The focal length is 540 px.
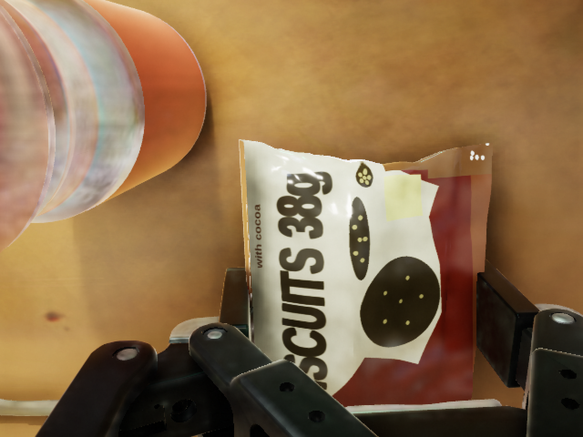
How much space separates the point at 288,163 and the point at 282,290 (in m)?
0.035

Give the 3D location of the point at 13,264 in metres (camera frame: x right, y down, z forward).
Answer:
(-0.103, 0.017, 0.200)

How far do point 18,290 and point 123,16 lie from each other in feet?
0.399

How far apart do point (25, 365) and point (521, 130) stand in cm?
19.9

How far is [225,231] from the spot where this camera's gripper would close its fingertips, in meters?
0.047

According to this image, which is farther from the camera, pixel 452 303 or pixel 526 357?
pixel 452 303

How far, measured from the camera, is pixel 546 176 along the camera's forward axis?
17.0 cm

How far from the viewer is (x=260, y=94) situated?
174 mm

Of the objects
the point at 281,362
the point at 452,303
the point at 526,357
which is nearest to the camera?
the point at 281,362

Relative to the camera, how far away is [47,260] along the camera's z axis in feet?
0.650

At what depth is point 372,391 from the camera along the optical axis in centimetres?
15.0

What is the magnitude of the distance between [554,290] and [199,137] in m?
0.128

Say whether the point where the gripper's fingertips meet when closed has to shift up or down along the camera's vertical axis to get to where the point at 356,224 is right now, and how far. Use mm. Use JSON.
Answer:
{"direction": "up", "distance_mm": 20}

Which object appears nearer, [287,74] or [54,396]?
[287,74]

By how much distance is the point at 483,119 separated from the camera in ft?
0.550

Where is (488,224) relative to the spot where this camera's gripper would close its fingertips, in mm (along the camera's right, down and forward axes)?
(44, -19, 1)

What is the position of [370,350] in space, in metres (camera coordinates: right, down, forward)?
(0.021, 0.036, 0.146)

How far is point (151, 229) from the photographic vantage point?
0.190 m

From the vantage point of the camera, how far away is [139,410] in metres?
0.112

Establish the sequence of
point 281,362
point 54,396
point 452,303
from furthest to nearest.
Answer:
point 54,396, point 452,303, point 281,362

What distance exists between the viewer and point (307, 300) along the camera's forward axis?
14.6 cm

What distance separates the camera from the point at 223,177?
0.182 m

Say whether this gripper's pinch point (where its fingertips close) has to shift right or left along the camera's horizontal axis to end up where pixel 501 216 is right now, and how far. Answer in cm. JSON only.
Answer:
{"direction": "right", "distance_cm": 4.8}

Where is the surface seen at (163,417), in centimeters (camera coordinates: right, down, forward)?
(-2.7, 4.3, 11.6)

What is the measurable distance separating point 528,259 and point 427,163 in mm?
55

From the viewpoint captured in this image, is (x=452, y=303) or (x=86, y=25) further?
(x=452, y=303)

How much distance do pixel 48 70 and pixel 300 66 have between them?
94 millimetres
